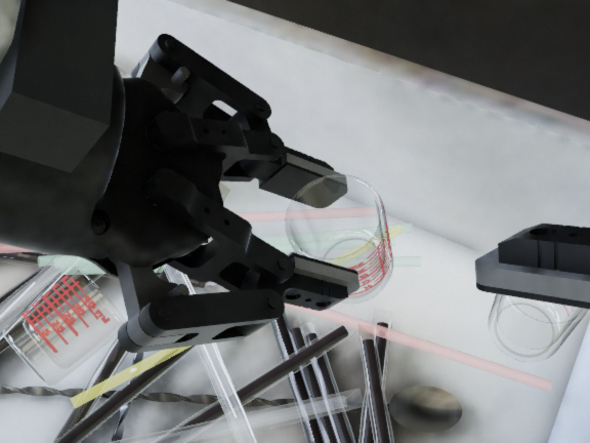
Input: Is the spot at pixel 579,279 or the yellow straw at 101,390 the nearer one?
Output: The spot at pixel 579,279
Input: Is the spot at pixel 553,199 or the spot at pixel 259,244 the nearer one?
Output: The spot at pixel 259,244
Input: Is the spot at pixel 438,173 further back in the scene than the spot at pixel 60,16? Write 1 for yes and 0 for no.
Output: 1
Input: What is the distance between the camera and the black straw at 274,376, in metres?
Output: Around 0.393 m
